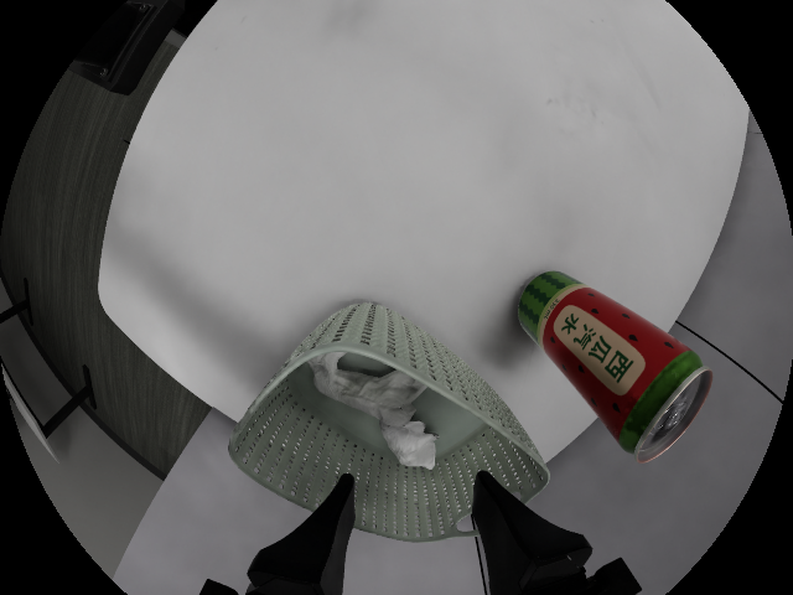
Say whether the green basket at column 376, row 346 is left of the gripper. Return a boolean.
True
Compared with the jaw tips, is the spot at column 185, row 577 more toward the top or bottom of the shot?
Bottom
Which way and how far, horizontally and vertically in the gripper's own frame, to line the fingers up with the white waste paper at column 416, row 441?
Right 0.9 centimeters, down 4.1 centimeters
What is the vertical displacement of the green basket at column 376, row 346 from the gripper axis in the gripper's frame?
Up 7.6 centimeters
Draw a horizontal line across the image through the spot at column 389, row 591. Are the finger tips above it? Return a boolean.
True
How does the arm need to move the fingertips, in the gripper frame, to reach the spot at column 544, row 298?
Right 8.9 centimeters, up 9.1 centimeters, forward 6.0 centimeters
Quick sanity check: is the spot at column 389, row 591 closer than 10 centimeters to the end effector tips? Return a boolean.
False
